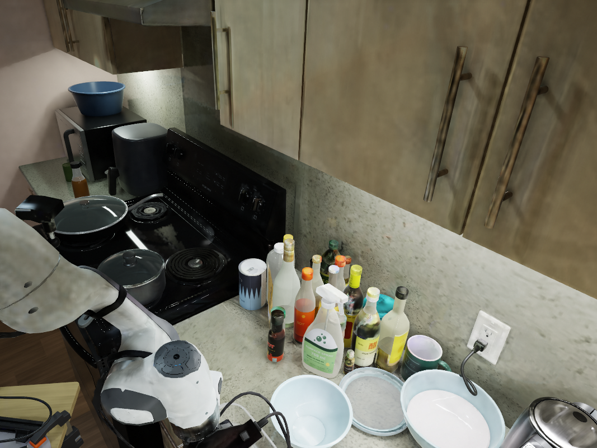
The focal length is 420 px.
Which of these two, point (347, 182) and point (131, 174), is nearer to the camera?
point (347, 182)

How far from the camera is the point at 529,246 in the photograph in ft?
1.830

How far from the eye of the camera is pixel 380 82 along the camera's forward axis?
0.653m

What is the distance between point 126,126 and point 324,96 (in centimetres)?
147.9

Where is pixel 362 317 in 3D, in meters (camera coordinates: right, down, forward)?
(0.160, 0.236, 1.070)

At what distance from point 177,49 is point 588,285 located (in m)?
1.609

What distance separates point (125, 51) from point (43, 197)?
32.19 inches

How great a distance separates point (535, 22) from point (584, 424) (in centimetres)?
68.7

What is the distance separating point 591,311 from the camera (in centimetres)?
80.7

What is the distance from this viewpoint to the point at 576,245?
516mm

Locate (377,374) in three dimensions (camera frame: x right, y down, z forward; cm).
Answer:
(21.0, 40.0, 112.3)

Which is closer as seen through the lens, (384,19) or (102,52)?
(384,19)

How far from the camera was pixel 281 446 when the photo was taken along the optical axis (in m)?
0.942

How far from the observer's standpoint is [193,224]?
5.433 ft

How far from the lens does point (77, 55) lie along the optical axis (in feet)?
5.908

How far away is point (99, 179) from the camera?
208.4 centimetres

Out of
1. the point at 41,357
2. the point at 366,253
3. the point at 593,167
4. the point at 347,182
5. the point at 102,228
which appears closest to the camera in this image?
the point at 593,167

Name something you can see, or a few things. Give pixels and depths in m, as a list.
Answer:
- orange sauce bottle [302,306]: 1.130 m
- cabinet door [259,96]: 0.895 m
- blue bowl [436,381]: 1.041 m
